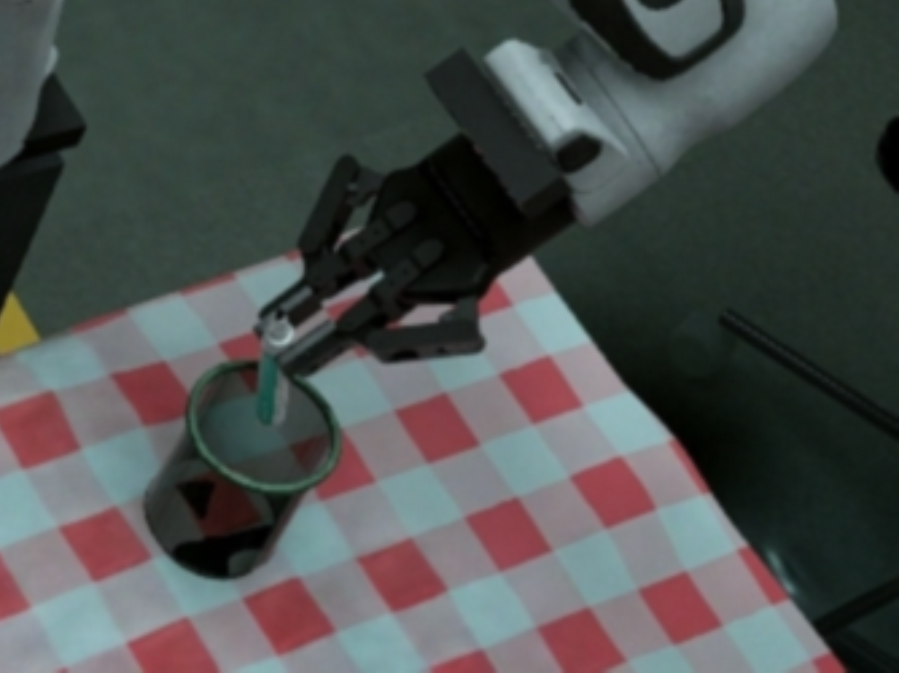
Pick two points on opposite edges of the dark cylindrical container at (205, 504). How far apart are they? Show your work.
Actual size ≈ 7.9 cm
Opposite edges: (175, 442), (304, 500)
Size in pixels = √((304 − 175)² + (500 − 442)²) = 141 px
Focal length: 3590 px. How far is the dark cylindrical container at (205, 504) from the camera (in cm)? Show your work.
Depth = focal length × actual size ÷ size in pixels = 3590 × 7.9 ÷ 141 = 201.1 cm
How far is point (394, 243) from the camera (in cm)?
189.8
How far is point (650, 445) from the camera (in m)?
2.193
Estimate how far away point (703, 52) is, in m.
1.836
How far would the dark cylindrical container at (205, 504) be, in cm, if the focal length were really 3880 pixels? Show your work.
Depth = focal length × actual size ÷ size in pixels = 3880 × 7.9 ÷ 141 = 217.4 cm
